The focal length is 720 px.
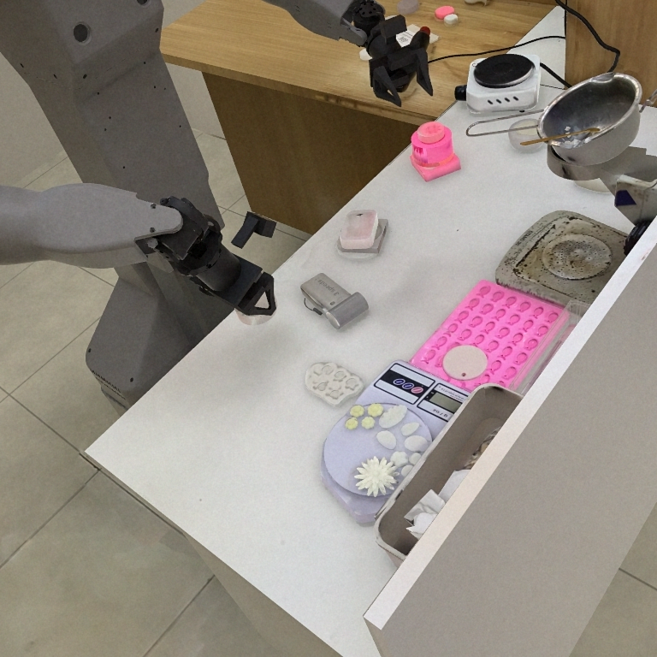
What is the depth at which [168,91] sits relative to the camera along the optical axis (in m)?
1.264

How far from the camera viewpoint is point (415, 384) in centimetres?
101.4

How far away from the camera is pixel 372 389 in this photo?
3.335 ft

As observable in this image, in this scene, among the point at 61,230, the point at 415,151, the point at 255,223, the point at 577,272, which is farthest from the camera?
the point at 415,151

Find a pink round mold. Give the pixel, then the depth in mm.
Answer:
[429,151], 1313 mm

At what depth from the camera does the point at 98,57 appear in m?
1.089

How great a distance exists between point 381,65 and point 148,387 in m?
0.917

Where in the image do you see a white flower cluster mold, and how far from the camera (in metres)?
[331,390], 1.050 metres

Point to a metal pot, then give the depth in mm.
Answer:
(621, 95), 941 mm

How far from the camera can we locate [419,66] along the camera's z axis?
1339 millimetres

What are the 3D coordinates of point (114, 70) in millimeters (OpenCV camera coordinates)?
(-346, -416, 1154)

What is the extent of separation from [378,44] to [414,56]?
0.077 metres

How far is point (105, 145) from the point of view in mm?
1211

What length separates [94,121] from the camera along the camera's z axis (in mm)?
1178

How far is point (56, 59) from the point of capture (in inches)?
42.68

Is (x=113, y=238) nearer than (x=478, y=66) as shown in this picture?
Yes

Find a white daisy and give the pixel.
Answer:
[375,482]

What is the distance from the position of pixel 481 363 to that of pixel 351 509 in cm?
28.7

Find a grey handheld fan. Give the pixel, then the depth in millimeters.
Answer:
(339, 298), 1159 millimeters

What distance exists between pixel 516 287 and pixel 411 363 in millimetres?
209

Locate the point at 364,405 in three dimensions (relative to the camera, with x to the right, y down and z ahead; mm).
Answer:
(50, 107, 986)

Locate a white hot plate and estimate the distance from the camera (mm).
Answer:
(493,77), 1426 mm

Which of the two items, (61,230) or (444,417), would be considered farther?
(444,417)
